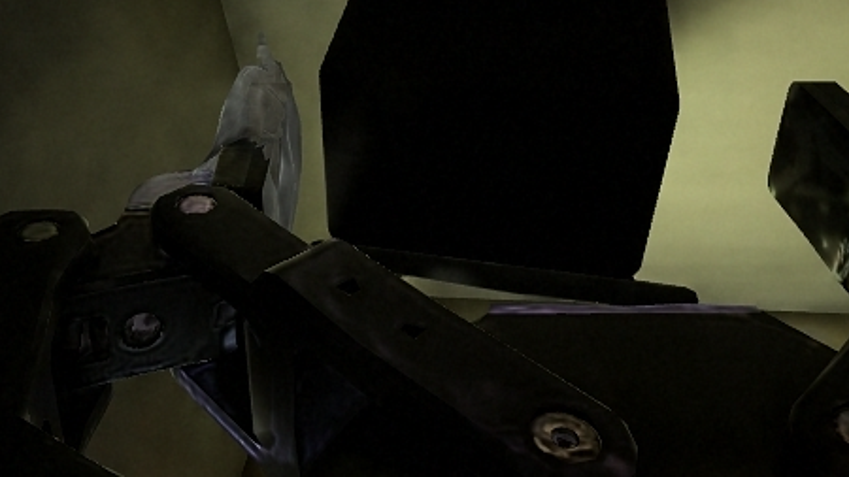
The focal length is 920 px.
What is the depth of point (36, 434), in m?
0.08
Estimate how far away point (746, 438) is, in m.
0.09
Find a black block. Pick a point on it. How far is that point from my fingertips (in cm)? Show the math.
Where the fingertips would meet: pixel (522, 106), depth: about 17.4 cm
Black block: pixel (538, 185), depth: about 16.2 cm
Ahead = object depth - fingertip depth = 16.2 - 17.4 = -1.2 cm
Right of the fingertips: about 0.1 cm
Down from the fingertips: about 1.5 cm
Total distance = sqrt(ahead^2 + right^2 + down^2) = sqrt((-1.2)^2 + 0.1^2 + 1.5^2) = 1.9 cm
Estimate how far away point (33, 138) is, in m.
0.16
